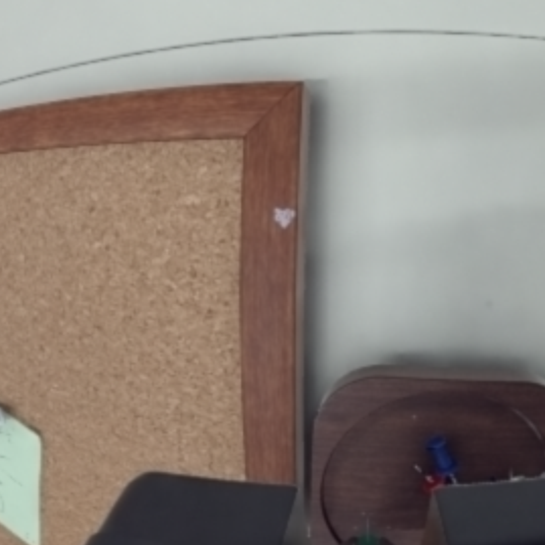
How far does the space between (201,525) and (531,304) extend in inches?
5.38

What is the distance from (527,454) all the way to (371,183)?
108 millimetres

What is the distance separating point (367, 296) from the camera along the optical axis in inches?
6.02

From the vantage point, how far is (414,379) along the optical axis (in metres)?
0.138

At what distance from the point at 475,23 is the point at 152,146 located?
4.67 inches

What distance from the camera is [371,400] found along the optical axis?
0.466 ft

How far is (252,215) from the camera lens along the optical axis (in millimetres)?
143

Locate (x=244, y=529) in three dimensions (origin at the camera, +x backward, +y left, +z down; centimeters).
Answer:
(-4.1, 0.4, 2.5)

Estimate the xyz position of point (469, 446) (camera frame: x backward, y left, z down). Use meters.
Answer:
(-0.139, -0.063, 0.059)

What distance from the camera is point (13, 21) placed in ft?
0.590

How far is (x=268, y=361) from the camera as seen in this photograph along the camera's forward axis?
0.147 m

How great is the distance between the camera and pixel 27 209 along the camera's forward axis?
16.8cm

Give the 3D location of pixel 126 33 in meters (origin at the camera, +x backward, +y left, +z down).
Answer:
(-0.165, 0.062, -0.093)

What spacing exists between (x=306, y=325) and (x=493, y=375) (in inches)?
2.56

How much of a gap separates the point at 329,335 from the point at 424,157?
0.068m

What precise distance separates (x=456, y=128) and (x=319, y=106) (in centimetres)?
4.7

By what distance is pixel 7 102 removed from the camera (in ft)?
0.602

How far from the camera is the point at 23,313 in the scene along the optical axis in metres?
0.174
